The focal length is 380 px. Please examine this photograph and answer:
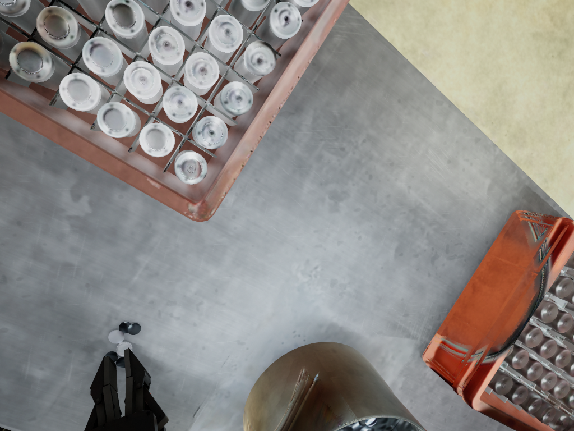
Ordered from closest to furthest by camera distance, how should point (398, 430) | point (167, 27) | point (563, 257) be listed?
point (167, 27) < point (398, 430) < point (563, 257)

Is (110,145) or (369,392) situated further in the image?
(369,392)

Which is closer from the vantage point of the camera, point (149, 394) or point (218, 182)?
point (218, 182)

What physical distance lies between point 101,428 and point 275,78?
0.413 metres

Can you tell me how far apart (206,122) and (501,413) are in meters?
0.573

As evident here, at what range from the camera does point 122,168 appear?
343 millimetres

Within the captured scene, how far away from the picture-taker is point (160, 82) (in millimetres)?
368

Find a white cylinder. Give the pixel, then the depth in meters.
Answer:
[206, 77], 0.378 meters

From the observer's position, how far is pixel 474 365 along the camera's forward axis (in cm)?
55.8

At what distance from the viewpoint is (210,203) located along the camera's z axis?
14.61 inches

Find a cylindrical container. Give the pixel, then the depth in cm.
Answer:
[302, 379], 50.0 cm

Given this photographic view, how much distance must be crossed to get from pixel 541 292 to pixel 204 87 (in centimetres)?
51.5

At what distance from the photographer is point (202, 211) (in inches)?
14.58

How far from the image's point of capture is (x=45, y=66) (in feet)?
1.110

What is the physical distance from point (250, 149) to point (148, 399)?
1.036ft

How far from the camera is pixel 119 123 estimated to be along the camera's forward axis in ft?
1.186

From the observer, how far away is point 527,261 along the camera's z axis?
0.577 meters

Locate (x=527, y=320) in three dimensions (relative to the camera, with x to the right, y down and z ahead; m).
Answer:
(0.334, 0.146, 0.527)

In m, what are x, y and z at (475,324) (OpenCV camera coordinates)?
(0.296, 0.171, 0.596)

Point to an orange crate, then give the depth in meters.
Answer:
(472, 342), 0.584 meters
